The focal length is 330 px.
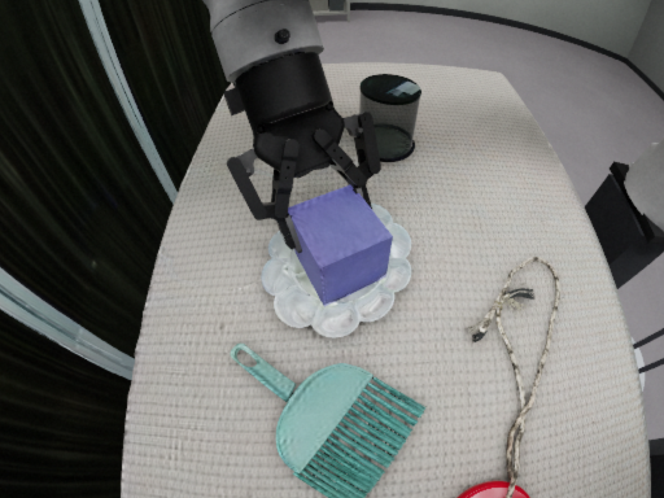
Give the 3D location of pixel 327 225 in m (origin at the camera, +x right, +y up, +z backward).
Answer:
(-0.004, 0.021, -0.280)

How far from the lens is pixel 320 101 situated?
0.795 ft

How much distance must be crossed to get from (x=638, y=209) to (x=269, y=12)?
0.600 m

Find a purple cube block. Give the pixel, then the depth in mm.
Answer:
(324, 223), 281 mm

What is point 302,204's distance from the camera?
0.968 feet

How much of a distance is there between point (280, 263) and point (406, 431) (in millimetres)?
214

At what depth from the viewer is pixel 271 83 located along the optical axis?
224 mm

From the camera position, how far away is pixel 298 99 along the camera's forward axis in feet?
0.759

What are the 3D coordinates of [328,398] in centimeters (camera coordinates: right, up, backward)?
(-0.4, -13.6, -27.5)

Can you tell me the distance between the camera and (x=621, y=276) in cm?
49.2

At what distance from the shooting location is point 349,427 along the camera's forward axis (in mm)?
261

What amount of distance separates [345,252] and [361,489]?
8.30 inches

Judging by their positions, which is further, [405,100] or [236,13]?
[405,100]

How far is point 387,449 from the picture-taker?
0.246 meters

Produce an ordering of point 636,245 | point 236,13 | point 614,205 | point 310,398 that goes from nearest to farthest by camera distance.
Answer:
point 236,13, point 310,398, point 636,245, point 614,205

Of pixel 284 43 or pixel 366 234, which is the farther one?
pixel 366 234

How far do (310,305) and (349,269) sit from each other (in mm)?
75

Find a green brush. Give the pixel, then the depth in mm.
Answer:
[308, 424], 262 mm

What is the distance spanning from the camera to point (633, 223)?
1.262 feet
